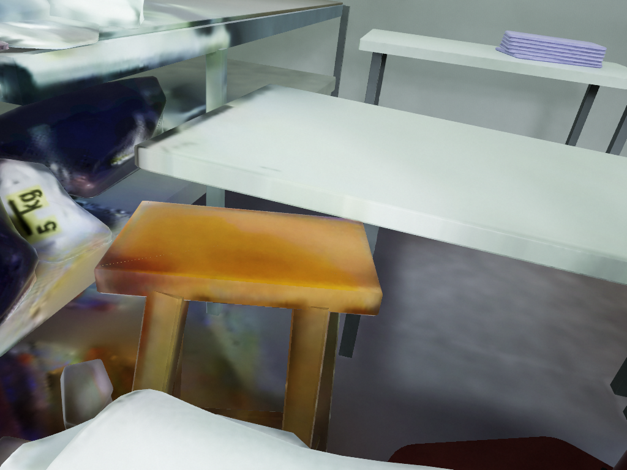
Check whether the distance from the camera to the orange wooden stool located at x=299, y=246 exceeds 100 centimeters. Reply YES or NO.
NO
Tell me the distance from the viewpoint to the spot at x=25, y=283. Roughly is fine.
approx. 67 centimeters
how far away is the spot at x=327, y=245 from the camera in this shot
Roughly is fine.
approx. 57 centimeters
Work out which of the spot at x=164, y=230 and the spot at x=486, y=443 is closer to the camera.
the spot at x=164, y=230
